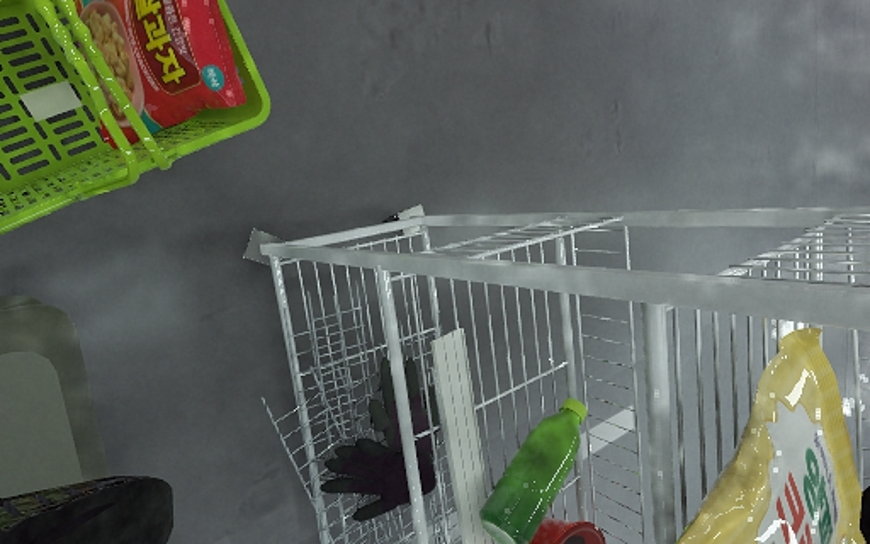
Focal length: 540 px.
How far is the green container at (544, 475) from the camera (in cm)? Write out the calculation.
Real span ≈ 5.8 cm
Edges: (513, 457), (562, 485)
Span in the image = √((562 - 513)² + (485 - 457)²) = 56 px
Distance from the camera = focal length · real span / span in the image = 540 · 5.8 / 56 = 55.9 cm
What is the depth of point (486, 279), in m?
0.384
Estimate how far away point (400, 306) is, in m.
0.950
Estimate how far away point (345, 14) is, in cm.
84.5
